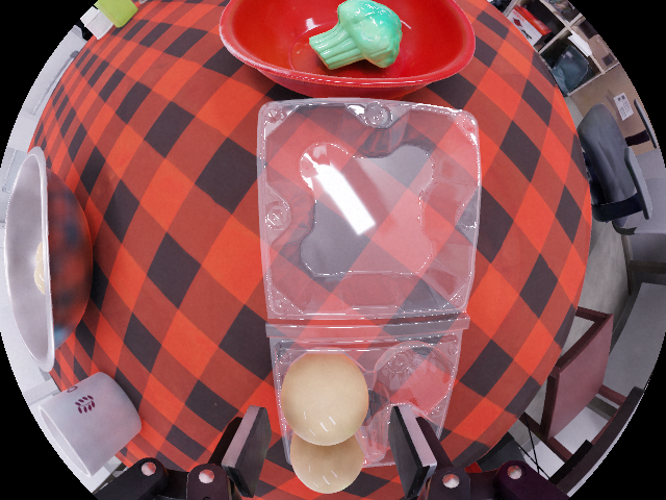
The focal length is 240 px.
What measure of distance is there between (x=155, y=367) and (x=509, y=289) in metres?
0.293

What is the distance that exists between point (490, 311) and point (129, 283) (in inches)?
11.20

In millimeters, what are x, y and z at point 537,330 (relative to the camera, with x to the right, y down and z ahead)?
(178, 70, 143)

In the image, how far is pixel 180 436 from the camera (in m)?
0.145

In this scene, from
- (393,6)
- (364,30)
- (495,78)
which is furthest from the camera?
(495,78)

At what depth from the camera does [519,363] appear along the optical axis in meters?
0.143

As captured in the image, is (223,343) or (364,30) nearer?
(364,30)

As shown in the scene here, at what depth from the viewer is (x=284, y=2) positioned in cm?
11.2

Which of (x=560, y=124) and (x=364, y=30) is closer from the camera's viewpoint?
(x=364, y=30)

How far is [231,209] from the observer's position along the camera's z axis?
14.2 centimetres

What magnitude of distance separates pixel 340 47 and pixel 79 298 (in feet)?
0.887

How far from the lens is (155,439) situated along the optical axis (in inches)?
5.74

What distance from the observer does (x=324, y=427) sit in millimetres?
75

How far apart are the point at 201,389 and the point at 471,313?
21.2 centimetres

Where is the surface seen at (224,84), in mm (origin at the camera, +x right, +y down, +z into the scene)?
(-85, -129, 140)

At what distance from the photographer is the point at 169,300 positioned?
0.469 feet

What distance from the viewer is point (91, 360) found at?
145 mm
